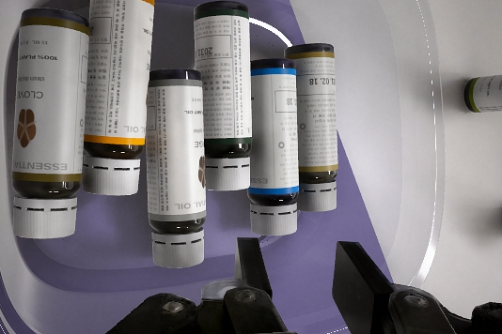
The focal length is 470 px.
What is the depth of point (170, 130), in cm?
18.1
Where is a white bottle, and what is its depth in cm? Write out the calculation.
Position in the image: (179, 213)
Edges: (172, 68), (177, 233)
Apparent span = sqrt((177 - 172)^2 + (233 - 68)^2) = 165 px
Actual span: about 6.4 cm
Depth = focal length * actual span / apparent span = 470 * 6.4 / 165 = 18.2 cm
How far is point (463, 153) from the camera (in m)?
0.315
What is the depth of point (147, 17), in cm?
17.3
